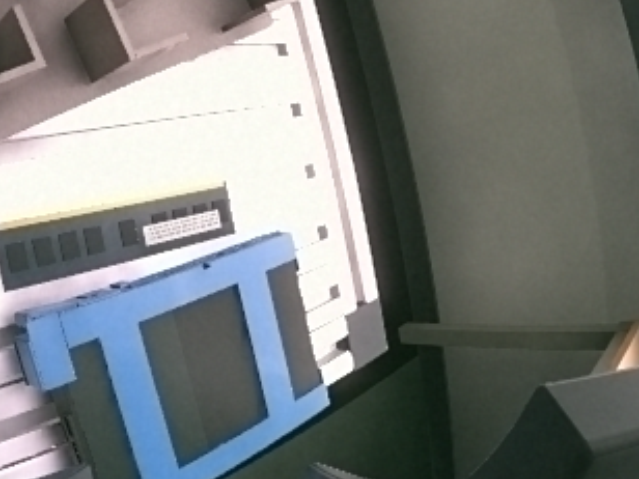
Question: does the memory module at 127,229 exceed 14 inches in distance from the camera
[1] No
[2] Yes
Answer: [1]

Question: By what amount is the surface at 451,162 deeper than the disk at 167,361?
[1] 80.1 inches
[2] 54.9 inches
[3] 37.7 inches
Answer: [2]

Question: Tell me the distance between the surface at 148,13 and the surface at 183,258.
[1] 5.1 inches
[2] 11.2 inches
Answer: [1]

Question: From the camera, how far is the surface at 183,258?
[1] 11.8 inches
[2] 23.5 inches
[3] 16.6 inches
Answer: [1]

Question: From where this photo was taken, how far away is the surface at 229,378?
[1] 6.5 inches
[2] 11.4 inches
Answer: [2]

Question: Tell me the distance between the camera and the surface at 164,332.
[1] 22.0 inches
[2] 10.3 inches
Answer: [2]

